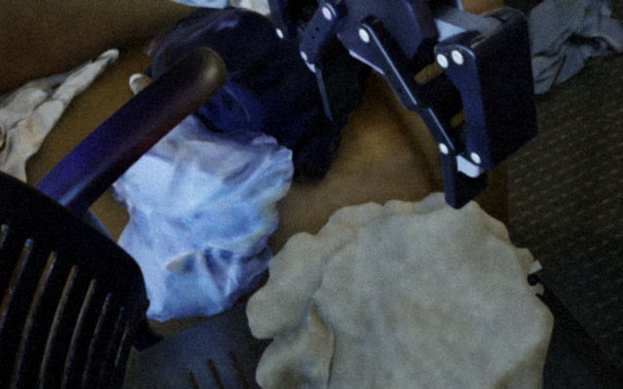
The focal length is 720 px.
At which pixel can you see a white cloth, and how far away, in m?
(39,109), 1.122 m

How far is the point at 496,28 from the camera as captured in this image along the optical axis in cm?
25.2

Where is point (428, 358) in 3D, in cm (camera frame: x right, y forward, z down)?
(10.0, 61.0, 13.9)

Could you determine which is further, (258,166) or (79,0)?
(79,0)

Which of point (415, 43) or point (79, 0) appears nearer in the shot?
point (415, 43)

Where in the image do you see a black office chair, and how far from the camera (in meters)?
(58,218), 0.592 meters

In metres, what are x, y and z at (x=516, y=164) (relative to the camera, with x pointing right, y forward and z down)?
(0.414, 1.452, -0.060)

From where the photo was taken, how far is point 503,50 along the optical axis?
25.2 centimetres

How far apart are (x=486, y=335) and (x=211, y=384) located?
31.5 cm

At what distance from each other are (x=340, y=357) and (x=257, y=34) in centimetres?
42.4

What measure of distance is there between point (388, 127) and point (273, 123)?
0.17 meters

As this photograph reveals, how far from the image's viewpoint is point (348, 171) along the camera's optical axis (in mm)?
927

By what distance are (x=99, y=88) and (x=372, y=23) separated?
0.94 metres

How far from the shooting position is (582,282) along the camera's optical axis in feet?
4.12

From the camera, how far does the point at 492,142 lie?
0.27 metres

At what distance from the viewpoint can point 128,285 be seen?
2.199 ft

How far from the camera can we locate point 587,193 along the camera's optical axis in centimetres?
137.1

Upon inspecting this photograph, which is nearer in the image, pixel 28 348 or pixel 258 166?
pixel 28 348

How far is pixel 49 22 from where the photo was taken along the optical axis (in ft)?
3.67
